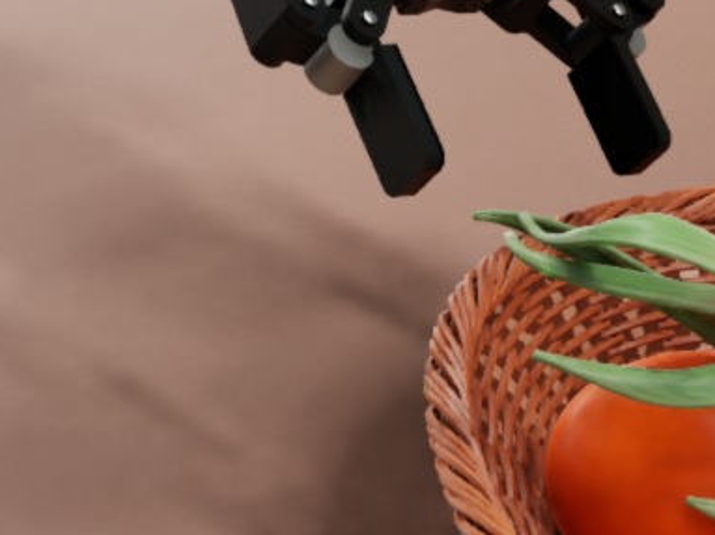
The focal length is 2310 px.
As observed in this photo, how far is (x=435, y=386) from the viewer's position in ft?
2.084

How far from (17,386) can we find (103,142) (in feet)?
0.605

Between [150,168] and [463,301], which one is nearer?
[463,301]

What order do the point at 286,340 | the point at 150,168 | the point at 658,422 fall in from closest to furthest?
the point at 658,422
the point at 286,340
the point at 150,168

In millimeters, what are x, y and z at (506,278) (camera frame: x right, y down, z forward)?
(45, 3, 695)

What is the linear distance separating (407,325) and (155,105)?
0.206m

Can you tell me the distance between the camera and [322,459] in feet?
2.363

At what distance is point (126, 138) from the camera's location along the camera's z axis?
0.923 meters

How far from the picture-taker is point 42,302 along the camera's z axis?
807mm

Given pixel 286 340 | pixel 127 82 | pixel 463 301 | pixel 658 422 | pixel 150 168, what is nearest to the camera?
pixel 658 422

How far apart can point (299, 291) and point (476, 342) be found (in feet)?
0.498

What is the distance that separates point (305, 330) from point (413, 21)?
0.276 meters

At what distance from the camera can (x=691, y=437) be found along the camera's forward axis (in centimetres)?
59.4

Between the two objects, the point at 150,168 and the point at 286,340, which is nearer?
the point at 286,340

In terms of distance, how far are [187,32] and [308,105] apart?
0.308ft

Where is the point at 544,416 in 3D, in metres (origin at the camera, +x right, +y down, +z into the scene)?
(0.055, 0.044, 0.677)

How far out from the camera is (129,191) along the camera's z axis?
0.882 metres

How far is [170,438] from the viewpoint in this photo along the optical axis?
2.397 ft

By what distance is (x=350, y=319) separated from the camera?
2.613 feet

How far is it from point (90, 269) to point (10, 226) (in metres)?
0.047

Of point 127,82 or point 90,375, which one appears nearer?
point 90,375

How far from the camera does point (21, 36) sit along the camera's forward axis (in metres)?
1.014

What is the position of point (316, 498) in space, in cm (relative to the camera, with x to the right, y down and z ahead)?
(-1.2, 7.0, 70.2)
